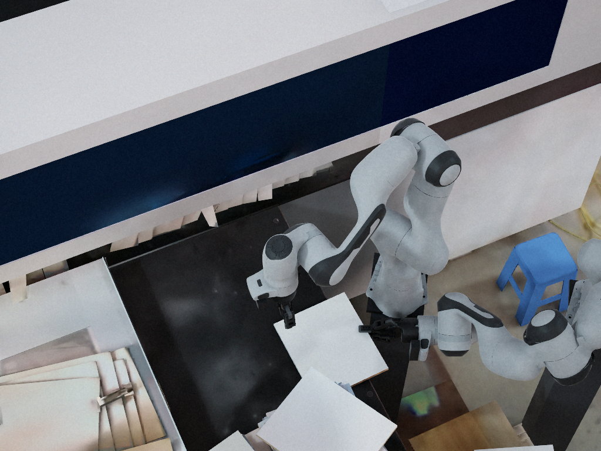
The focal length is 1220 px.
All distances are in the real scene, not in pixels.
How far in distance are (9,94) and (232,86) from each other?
0.58m

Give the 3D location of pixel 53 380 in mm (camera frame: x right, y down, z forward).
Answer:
(-687, 430, 3385)

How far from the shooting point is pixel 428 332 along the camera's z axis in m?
3.55

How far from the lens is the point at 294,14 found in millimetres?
3320

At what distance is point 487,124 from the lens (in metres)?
4.05

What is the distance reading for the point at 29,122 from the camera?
311.3 centimetres

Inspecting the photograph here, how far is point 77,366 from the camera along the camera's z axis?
134.03 inches

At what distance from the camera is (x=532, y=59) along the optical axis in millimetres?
3800

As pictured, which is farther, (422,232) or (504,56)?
(504,56)

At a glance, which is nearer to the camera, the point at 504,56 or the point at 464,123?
the point at 504,56

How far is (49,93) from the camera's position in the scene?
3.16 meters

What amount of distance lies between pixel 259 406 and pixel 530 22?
1.39m

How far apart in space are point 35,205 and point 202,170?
1.629 feet

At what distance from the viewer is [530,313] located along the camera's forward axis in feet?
15.12

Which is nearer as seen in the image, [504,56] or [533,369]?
[533,369]

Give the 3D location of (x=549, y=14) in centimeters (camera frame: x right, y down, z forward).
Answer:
(74.3, -63.1, 363.6)

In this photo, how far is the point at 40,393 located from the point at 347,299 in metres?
0.94
